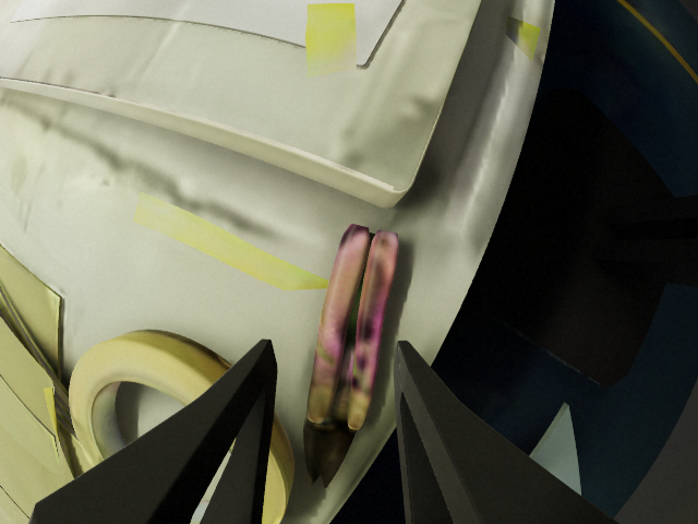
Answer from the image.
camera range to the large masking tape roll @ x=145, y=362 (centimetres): 8.7
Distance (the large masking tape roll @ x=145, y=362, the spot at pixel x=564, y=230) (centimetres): 71.6
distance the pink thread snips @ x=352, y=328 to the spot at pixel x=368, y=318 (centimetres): 0.8
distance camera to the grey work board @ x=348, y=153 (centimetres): 7.3
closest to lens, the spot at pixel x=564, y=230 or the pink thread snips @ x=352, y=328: pink thread snips @ x=352, y=328
